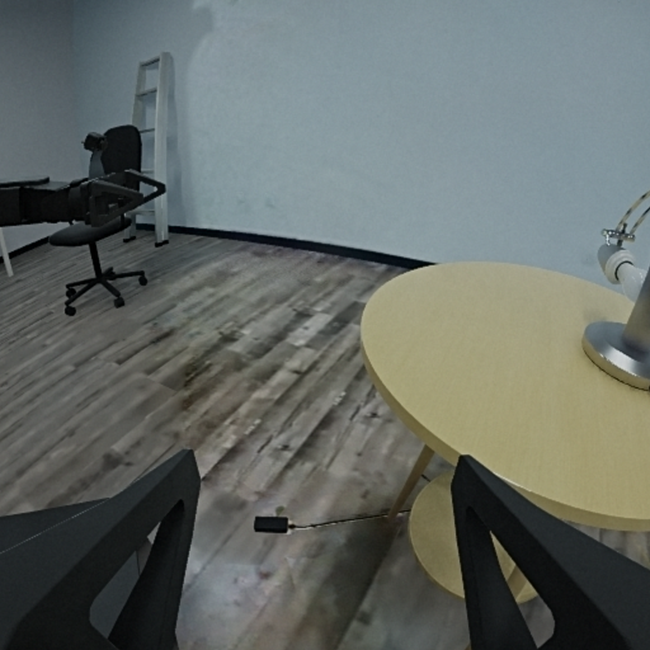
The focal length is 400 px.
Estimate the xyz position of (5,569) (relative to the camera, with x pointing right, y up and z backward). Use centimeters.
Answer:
(-5.2, -3.8, -4.1)

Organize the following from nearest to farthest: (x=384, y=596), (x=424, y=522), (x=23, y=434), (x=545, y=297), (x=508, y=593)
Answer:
(x=508, y=593), (x=545, y=297), (x=424, y=522), (x=384, y=596), (x=23, y=434)

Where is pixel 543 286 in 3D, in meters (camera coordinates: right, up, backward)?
(0.398, 0.076, -0.651)

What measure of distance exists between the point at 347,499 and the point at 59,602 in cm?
114.7

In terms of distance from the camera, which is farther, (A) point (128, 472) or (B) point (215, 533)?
(A) point (128, 472)

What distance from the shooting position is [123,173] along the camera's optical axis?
0.560 metres

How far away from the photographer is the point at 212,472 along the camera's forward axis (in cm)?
116.4

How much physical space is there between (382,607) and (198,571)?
476 millimetres

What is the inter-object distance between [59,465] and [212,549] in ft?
2.243

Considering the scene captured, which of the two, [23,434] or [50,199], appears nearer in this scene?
[50,199]

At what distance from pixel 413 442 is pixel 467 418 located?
1.001 m

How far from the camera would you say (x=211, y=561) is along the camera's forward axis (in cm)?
88.6

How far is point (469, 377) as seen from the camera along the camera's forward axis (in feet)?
1.339

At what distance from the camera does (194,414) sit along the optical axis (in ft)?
4.617

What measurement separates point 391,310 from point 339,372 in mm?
1126

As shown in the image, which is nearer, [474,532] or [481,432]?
[474,532]

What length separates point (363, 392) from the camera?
153.1cm

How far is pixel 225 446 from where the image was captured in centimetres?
127.0

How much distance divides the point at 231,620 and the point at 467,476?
95.6 centimetres

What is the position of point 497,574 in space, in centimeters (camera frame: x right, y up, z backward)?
(4.4, -6.3, -8.1)

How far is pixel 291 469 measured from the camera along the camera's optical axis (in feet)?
3.900

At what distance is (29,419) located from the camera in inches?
52.06

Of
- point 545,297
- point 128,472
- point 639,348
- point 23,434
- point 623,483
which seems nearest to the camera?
point 623,483
